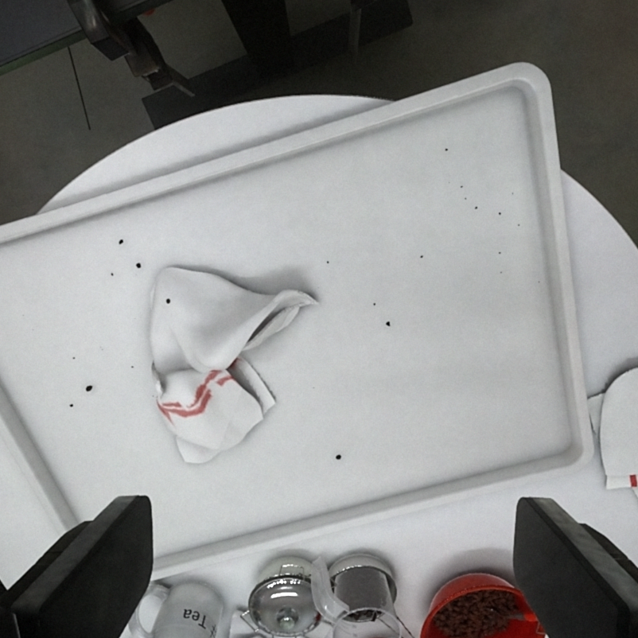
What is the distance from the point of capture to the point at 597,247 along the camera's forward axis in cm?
49.3

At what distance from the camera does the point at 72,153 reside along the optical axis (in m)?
1.139

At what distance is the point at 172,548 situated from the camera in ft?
1.947

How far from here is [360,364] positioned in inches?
20.62

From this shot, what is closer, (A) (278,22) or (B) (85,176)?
(B) (85,176)

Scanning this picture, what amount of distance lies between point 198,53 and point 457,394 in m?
0.984

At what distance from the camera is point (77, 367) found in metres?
0.522

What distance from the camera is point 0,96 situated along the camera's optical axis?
3.623 ft

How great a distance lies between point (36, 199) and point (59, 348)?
32.96 inches

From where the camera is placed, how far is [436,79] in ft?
3.595

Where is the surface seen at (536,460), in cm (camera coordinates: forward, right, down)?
(55.3, 26.7, 17.4)

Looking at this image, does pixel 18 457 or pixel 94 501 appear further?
pixel 94 501

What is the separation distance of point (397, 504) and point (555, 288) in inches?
12.22

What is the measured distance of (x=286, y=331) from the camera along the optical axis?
0.512m

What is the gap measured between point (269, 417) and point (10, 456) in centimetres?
31.6

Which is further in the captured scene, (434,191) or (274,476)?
(274,476)

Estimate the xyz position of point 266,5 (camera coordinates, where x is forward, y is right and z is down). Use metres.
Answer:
(0.654, -0.071, -0.432)
